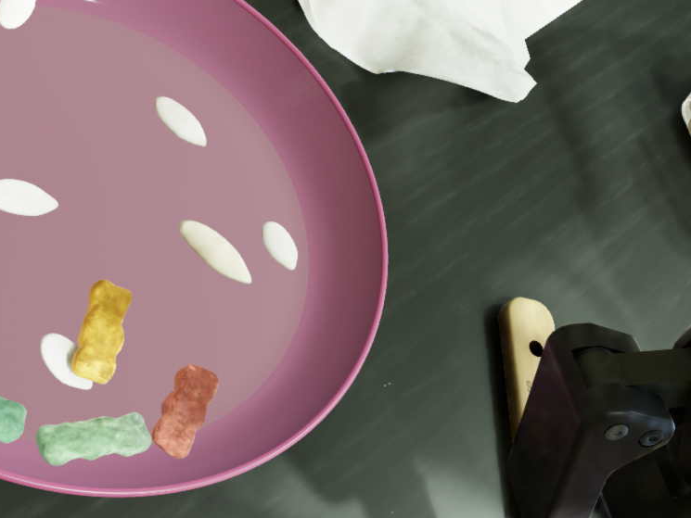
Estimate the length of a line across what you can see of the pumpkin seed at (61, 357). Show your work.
True size: about 1.6 cm
Edges: (52, 333), (74, 387)
Apparent size = sqrt((74 - 52)^2 + (387 - 333)^2) = 58 px
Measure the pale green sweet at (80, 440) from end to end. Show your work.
True size: about 2.9 cm
Edges: (38, 446), (148, 431)
Apparent size = sqrt((148 - 38)^2 + (446 - 431)^2) = 111 px
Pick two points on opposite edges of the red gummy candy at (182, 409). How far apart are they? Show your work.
True size: about 1.2 cm
Edges: (163, 401), (204, 419)
Apparent size = sqrt((204 - 163)^2 + (419 - 401)^2) = 45 px
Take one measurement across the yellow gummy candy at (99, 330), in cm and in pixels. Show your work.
True size: about 1.2 cm
Edges: (81, 326), (124, 337)
Apparent size = sqrt((124 - 81)^2 + (337 - 326)^2) = 44 px
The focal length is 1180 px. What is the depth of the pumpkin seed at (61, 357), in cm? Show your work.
Distance = focal length * true size / apparent size = 1180 * 1.6 / 58 = 32.6 cm
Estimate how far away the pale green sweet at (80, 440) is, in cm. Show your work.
Distance = focal length * true size / apparent size = 1180 * 2.9 / 111 = 30.8 cm
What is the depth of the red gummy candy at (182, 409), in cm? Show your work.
Distance = focal length * true size / apparent size = 1180 * 1.2 / 45 = 31.5 cm
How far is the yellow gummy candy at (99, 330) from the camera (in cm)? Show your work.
Distance = focal length * true size / apparent size = 1180 * 1.2 / 44 = 32.2 cm
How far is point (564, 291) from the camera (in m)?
0.438
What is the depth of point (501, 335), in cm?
40.9
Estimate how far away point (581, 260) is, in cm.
45.0
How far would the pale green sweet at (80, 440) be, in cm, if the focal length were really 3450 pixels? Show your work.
Distance = focal length * true size / apparent size = 3450 * 2.9 / 111 = 90.1 cm
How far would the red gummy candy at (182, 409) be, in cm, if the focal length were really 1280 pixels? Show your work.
Distance = focal length * true size / apparent size = 1280 * 1.2 / 45 = 34.1 cm
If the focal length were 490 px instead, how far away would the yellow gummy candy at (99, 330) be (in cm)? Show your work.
Distance = focal length * true size / apparent size = 490 * 1.2 / 44 = 13.4 cm
